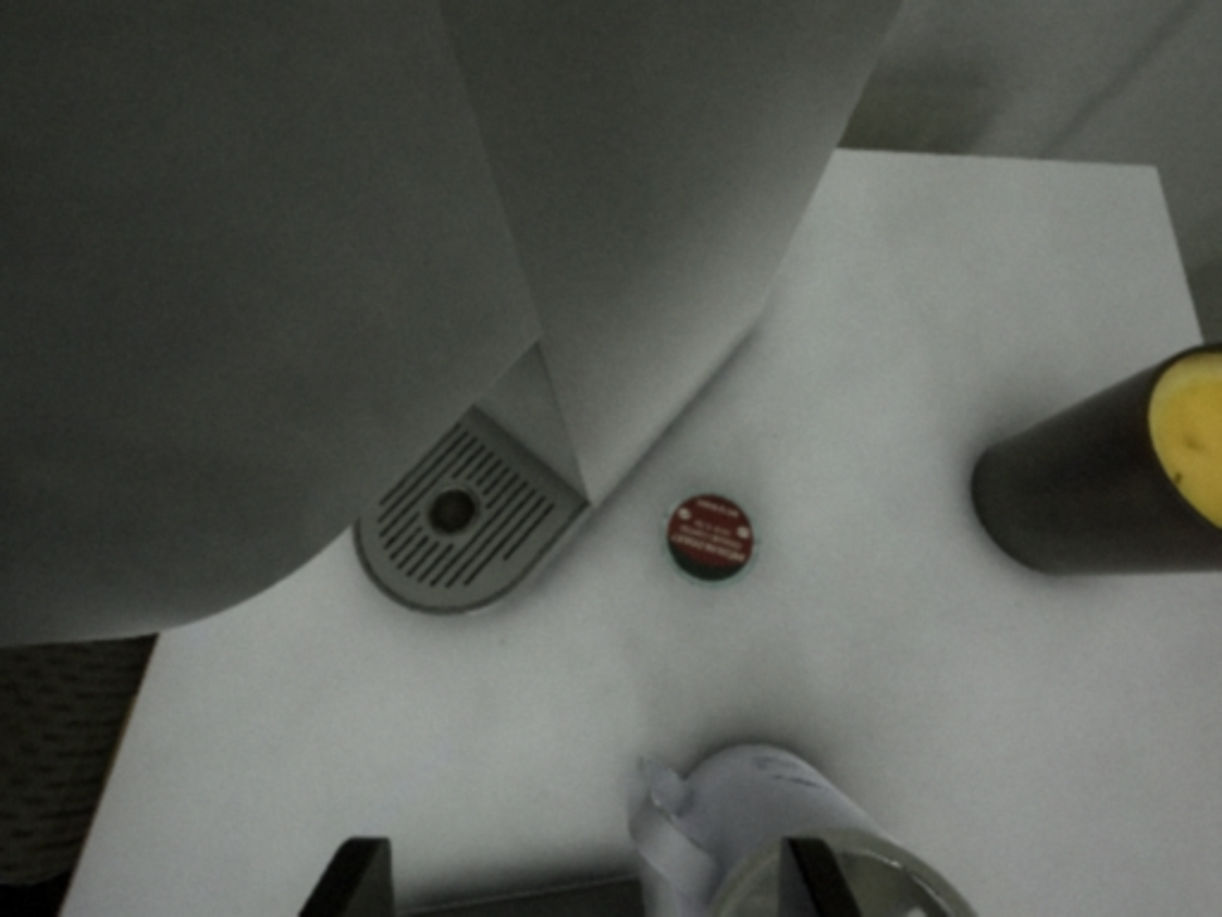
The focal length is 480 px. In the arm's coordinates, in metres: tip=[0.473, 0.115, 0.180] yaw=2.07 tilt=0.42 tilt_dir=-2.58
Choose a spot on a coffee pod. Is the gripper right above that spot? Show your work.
Coffee pod: pixel (707, 557)
Going straight down, the gripper lands at: (613, 690)
Error right in the image: about 0.045 m
Error up in the image: about 0.064 m
Image right, in the arm's axes = (cos(yaw), sin(yaw)) = (cos(2.07), sin(2.07)) = (-0.479, 0.878)
Image up, in the arm's axes = (-sin(yaw), cos(yaw)) = (-0.878, -0.479)
Move = error right * image right + error up * image up = 0.045 * (-0.479, 0.878) + 0.064 * (-0.878, -0.479) = (-0.078, 0.009) m
New position = tip + move = (0.473, 0.115) + (-0.078, 0.009) = (0.395, 0.124) m
Length of the move = sqrt((-0.078)^2 + 0.009^2) = 0.079 m
Lined up (within 0.02 m)? 0.079 >= 0.02, so no
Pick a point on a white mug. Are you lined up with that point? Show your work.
White mug: pixel (745, 820)
Going straight down, the gripper lands at: (613, 690)
Error right in the image: about 0.049 m
Error up in the image: about -0.030 m
Image right, in the arm's axes = (cos(yaw), sin(yaw)) = (cos(2.07), sin(2.07)) = (-0.479, 0.878)
Image up, in the arm's axes = (-sin(yaw), cos(yaw)) = (-0.878, -0.479)
Move = error right * image right + error up * image up = 0.049 * (-0.479, 0.878) + (-0.030) * (-0.878, -0.479) = (0.003, 0.057) m
New position = tip + move = (0.473, 0.115) + (0.003, 0.057) = (0.476, 0.172) m
Length of the move = sqrt(0.003^2 + 0.057^2) = 0.057 m
Lined up (within 0.02 m)? 0.057 >= 0.02, so no
